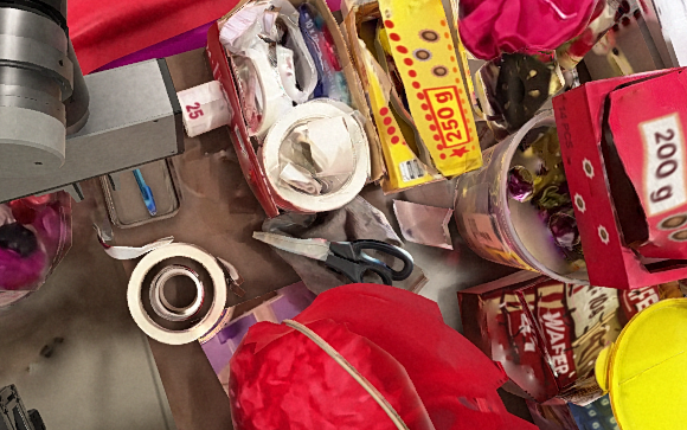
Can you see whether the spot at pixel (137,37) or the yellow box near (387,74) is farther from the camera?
the spot at pixel (137,37)

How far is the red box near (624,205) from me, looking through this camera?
676mm

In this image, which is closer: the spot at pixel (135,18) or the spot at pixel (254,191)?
the spot at pixel (254,191)

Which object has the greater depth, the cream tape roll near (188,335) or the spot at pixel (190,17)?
the spot at pixel (190,17)

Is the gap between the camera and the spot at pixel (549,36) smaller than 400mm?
no

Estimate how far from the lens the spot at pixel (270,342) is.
684mm

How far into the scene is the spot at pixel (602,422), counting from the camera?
770mm

